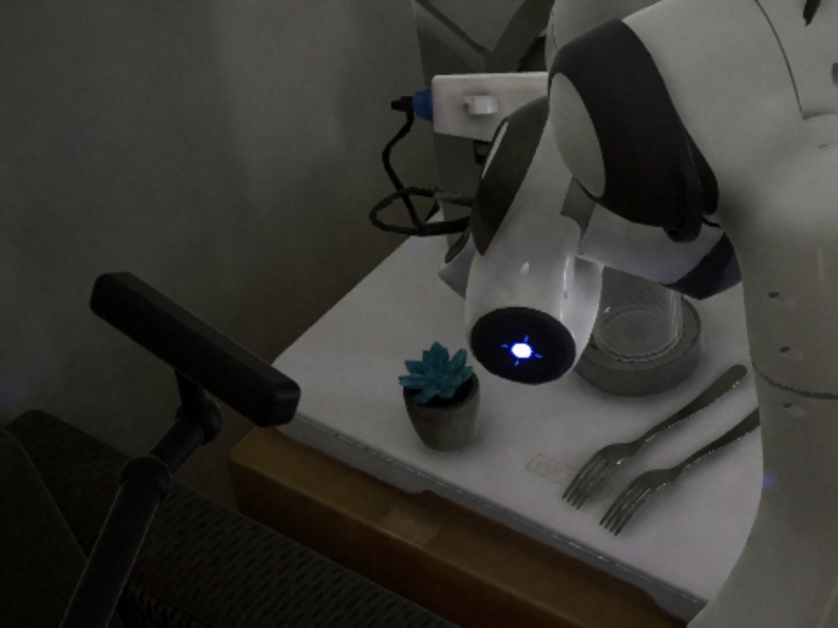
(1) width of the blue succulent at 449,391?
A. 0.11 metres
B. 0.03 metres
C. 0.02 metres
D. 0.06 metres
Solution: D
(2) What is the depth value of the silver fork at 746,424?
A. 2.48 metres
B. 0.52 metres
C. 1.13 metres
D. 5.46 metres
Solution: A
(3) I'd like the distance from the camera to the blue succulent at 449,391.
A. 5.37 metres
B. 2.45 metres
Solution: B
